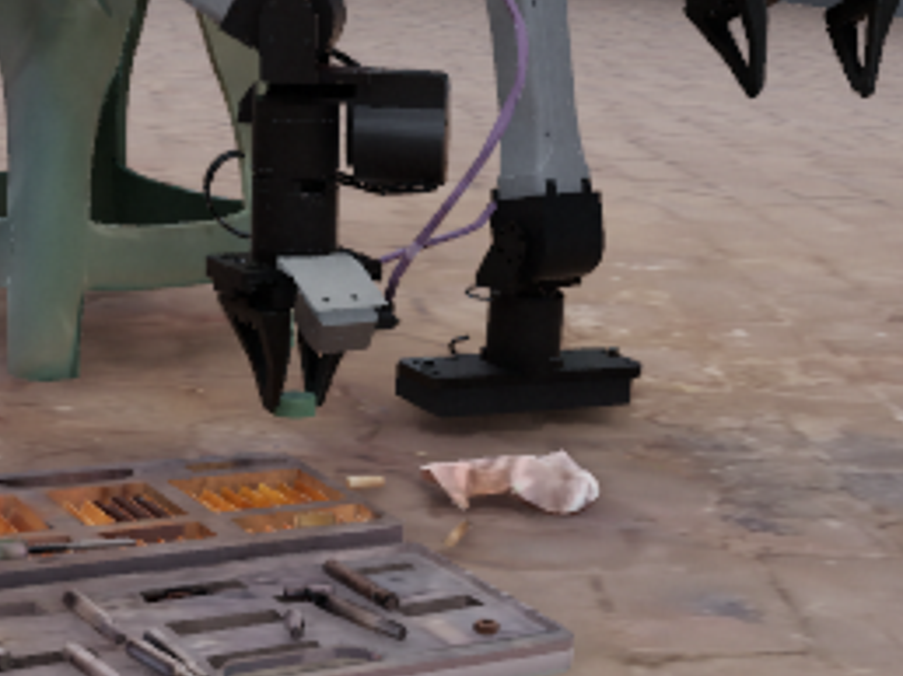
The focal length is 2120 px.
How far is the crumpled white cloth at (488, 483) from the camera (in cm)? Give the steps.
Physical size ~ 11.6 cm
Opposite edges: (431, 483), (594, 483)
Size in pixels = 594 - 431 = 163 px
Depth = focal length * physical size / size in pixels = 2120 * 11.6 / 163 = 150.9 cm
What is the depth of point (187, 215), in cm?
203.8
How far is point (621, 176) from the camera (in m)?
3.236
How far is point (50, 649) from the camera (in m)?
1.152
